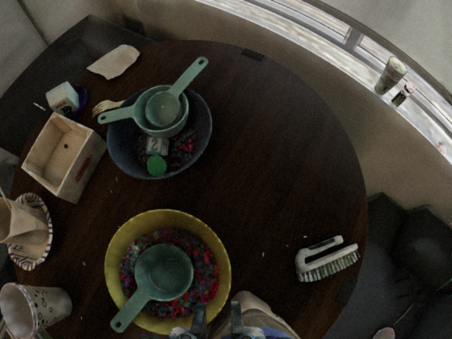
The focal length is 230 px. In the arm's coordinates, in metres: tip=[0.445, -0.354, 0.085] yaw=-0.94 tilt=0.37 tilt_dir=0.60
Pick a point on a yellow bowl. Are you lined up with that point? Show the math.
Yellow bowl: at (120, 239)
Where the gripper would land: (221, 282)
Gap right in the picture ≈ -0.144 m
Gap up in the picture ≈ 0.054 m
Picture right, in the arm's axes = (cos(yaw), sin(yaw)) = (cos(-0.94), sin(-0.94)) = (0.590, -0.808)
Picture up, in the arm's axes = (-sin(yaw), cos(yaw)) = (0.808, 0.590)
Move = gap right × picture right + gap up × picture up = -0.144 × (0.590, -0.808) + 0.054 × (0.808, 0.590) = (-0.041, 0.148) m
New position = tip + move = (0.445, -0.354) + (-0.041, 0.148) = (0.404, -0.206) m
Distance to move = √((-0.041)² + 0.148²) = 0.154 m
Lined up (within 0.02 m)? 0.154 ≥ 0.02, so no
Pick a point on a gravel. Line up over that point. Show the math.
Gravel: at (208, 283)
Where the gripper would land: (221, 282)
Gap right in the picture ≈ -0.018 m
Gap up in the picture ≈ -0.002 m
Picture right, in the arm's axes = (cos(yaw), sin(yaw)) = (cos(-0.94), sin(-0.94)) = (0.590, -0.808)
Picture up, in the arm's axes = (-sin(yaw), cos(yaw)) = (0.808, 0.590)
Move = gap right × picture right + gap up × picture up = -0.018 × (0.590, -0.808) + (-0.002) × (0.808, 0.590) = (-0.012, 0.013) m
New position = tip + move = (0.445, -0.354) + (-0.012, 0.013) = (0.433, -0.341) m
Distance to move = √((-0.012)² + 0.013²) = 0.018 m
Lined up already (within 0.02 m)? 0.018 < 0.02, so yes
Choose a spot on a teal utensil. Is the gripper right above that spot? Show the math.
Teal utensil: at (160, 103)
Where the gripper would land: (221, 282)
Gap right in the picture ≈ -0.108 m
Gap up in the picture ≈ 0.291 m
Picture right, in the arm's axes = (cos(yaw), sin(yaw)) = (cos(-0.94), sin(-0.94)) = (0.590, -0.808)
Picture up, in the arm's axes = (-sin(yaw), cos(yaw)) = (0.808, 0.590)
Move = gap right × picture right + gap up × picture up = -0.108 × (0.590, -0.808) + 0.291 × (0.808, 0.590) = (0.171, 0.259) m
New position = tip + move = (0.445, -0.354) + (0.171, 0.259) = (0.616, -0.095) m
Distance to move = √(0.171² + 0.259²) = 0.310 m
Lined up (within 0.02 m)? 0.310 ≥ 0.02, so no
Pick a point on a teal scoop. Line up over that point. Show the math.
Teal scoop: at (166, 264)
Where the gripper would land: (221, 282)
Gap right in the picture ≈ -0.081 m
Gap up in the picture ≈ 0.022 m
Picture right, in the arm's axes = (cos(yaw), sin(yaw)) = (cos(-0.94), sin(-0.94)) = (0.590, -0.808)
Picture up, in the arm's axes = (-sin(yaw), cos(yaw)) = (0.808, 0.590)
Move = gap right × picture right + gap up × picture up = -0.081 × (0.590, -0.808) + 0.022 × (0.808, 0.590) = (-0.030, 0.078) m
New position = tip + move = (0.445, -0.354) + (-0.030, 0.078) = (0.415, -0.276) m
Distance to move = √((-0.030)² + 0.078²) = 0.084 m
Lined up already (within 0.02 m)? 0.084 ≥ 0.02, so no
